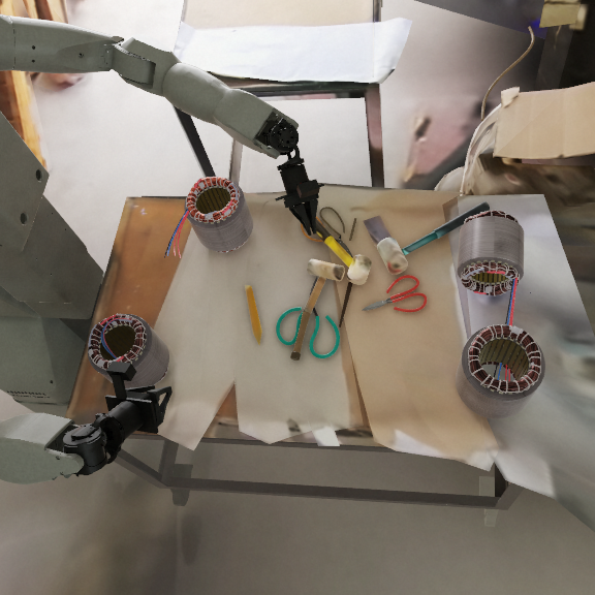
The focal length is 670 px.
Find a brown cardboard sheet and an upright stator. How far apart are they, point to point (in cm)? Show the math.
Brown cardboard sheet: pixel (421, 374), depth ≈ 148.2 cm
Upright stator: pixel (479, 401), depth ≈ 133.1 cm
Gap in the image plane ≈ 10.2 cm
Depth gap = 148.2 - 133.1 = 15.1 cm
Total distance = √(gap in the image plane² + depth gap²) = √(10.2² + 15.1²) = 18.2 cm
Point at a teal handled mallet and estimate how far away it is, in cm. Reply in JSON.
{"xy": [384, 250], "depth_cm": 158.3}
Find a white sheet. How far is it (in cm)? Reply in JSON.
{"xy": [335, 42], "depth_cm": 197.2}
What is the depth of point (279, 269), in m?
1.645
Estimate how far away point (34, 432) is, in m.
1.111
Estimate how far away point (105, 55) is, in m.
1.568
